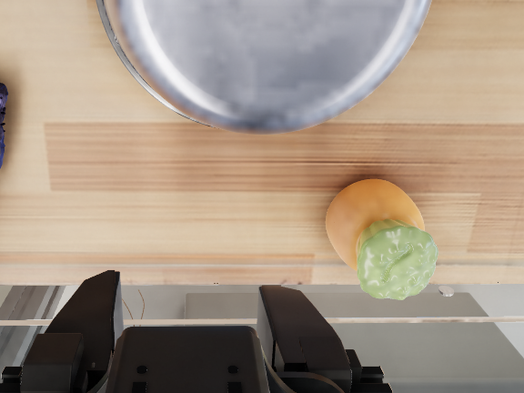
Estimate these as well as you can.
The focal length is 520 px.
length estimate for the toy (centimetres): 5.1
the toy grasp width (centimetres): 3.5
